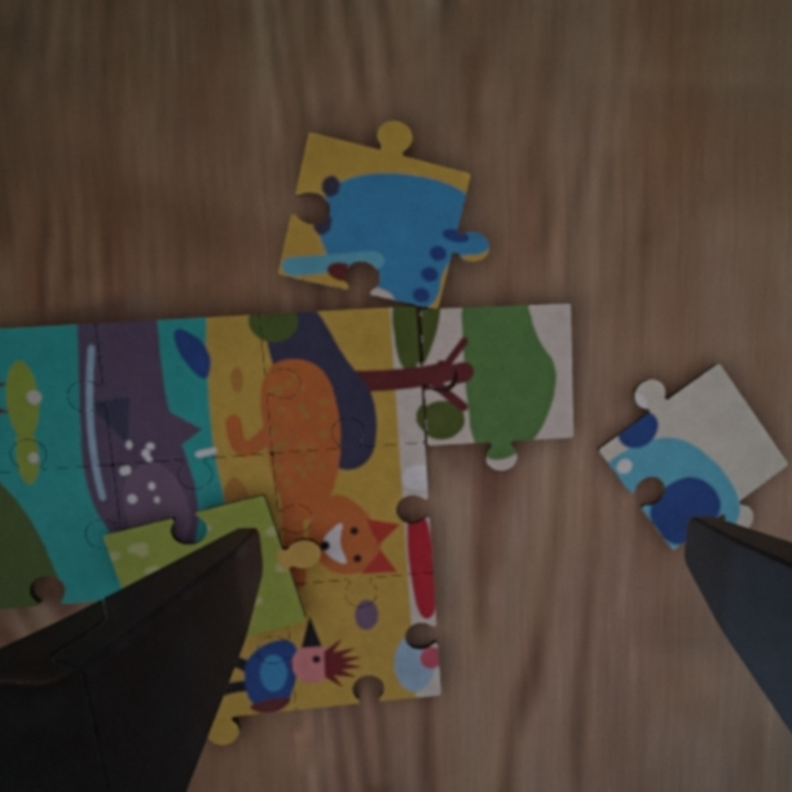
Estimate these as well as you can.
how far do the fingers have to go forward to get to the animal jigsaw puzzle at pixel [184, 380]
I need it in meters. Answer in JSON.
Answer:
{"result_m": 0.091}
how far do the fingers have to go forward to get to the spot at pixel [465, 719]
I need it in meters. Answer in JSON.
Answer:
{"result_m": 0.083}
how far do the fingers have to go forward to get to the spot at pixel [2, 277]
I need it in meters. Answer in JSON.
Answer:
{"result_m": 0.094}
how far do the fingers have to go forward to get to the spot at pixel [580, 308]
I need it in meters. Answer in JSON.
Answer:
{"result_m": 0.111}
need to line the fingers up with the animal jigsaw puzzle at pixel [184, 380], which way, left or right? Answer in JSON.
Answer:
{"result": "left"}
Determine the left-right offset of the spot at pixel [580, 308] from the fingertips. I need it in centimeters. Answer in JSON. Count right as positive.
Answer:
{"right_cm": 5.4}
